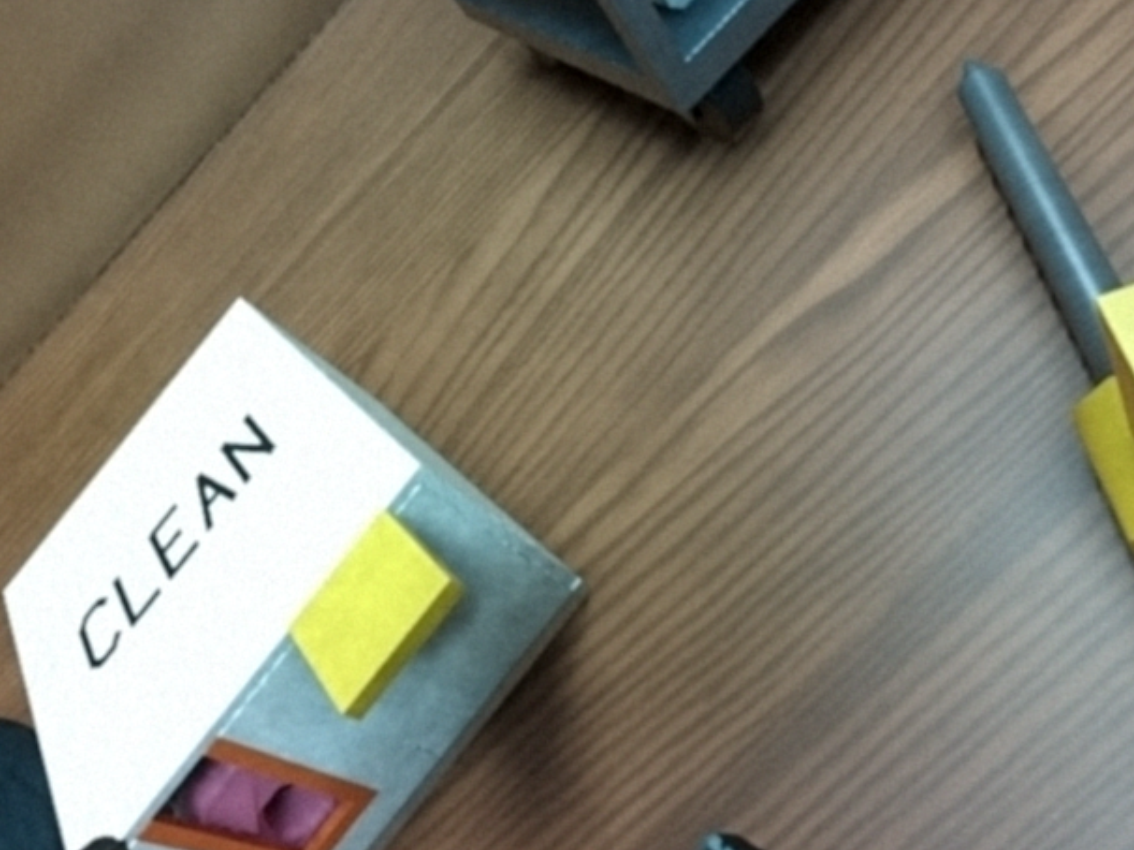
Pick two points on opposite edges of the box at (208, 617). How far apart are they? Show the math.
True span ~ 12.3 cm
Endpoints: (71, 507), (428, 793)
Apparent span = sqrt((428 - 71)**2 + (793 - 507)**2) = 457 px
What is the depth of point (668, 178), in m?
0.278
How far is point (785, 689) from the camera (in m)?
0.183
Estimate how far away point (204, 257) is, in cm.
45.5
